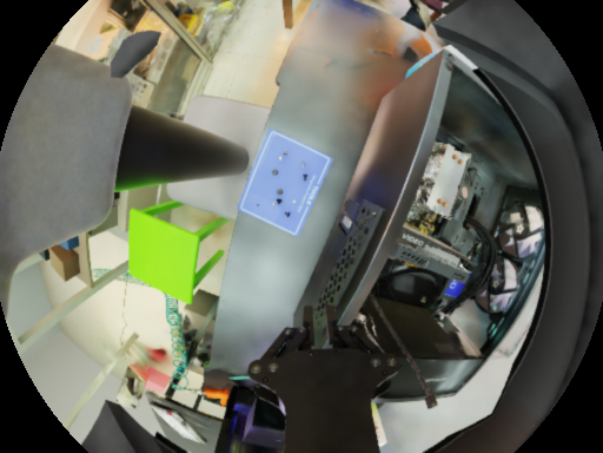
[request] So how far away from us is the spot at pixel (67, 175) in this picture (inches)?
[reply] Roughly 3.8 inches from the viewpoint.
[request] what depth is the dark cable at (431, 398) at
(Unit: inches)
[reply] Approximately 5.1 inches.
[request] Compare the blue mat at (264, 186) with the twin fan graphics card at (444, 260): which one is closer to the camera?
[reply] The twin fan graphics card, I think.
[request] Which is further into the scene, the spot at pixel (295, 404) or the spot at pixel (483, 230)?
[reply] The spot at pixel (483, 230) is further away.
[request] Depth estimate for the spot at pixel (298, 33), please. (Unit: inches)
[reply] 10.6 inches.
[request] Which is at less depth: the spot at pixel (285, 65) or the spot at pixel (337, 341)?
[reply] The spot at pixel (337, 341) is nearer the lens.
